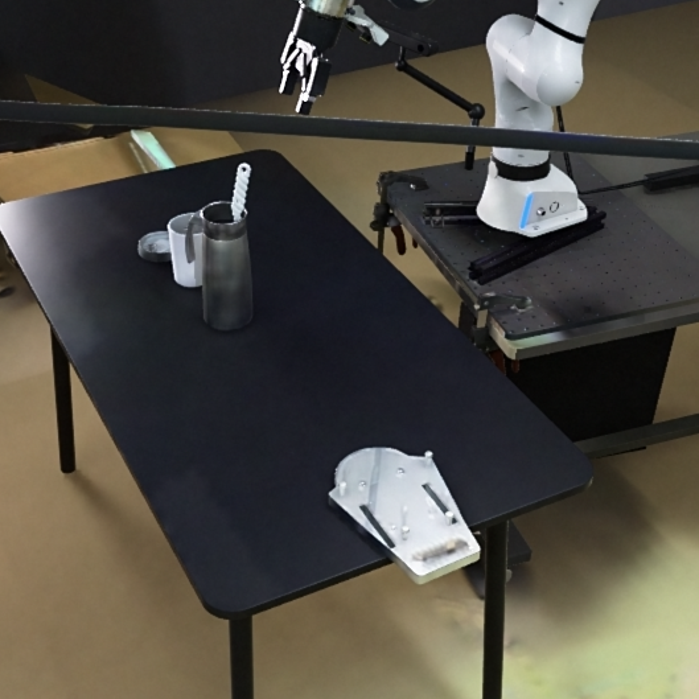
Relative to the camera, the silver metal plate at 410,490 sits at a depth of 6.1 feet.
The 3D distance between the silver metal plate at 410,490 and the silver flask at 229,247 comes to 1.9 feet.
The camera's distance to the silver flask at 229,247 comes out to 7.0 feet.
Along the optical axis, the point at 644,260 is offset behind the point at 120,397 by 1.1 feet.
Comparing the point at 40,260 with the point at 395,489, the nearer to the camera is the point at 395,489.
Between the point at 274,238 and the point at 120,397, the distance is 1.9 feet.
